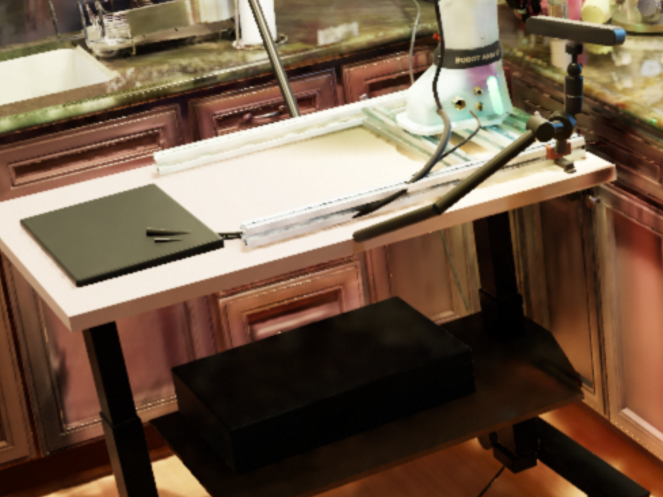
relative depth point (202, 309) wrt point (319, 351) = 0.7 m
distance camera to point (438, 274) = 4.3 m
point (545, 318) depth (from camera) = 4.0 m
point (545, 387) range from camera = 3.3 m
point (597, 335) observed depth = 3.8 m
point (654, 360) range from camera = 3.6 m
